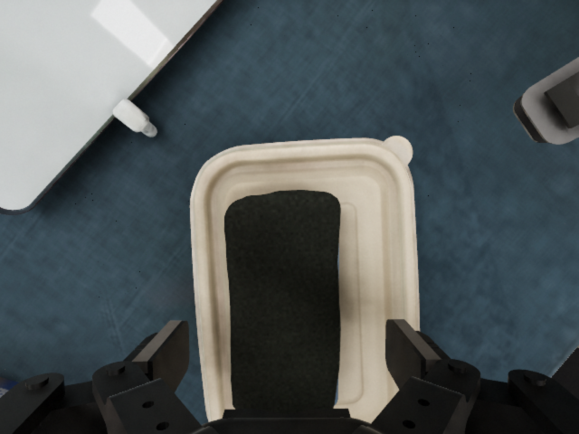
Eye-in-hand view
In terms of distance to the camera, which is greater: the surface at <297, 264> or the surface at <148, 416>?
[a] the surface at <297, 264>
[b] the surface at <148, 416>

[a]

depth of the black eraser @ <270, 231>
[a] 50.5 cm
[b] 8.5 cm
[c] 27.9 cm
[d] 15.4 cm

[d]

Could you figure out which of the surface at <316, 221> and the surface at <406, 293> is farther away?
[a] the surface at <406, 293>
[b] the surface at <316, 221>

[a]

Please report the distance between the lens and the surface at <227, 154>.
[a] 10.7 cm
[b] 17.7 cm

[b]

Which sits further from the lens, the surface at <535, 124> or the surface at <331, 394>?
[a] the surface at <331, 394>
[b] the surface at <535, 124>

[a]

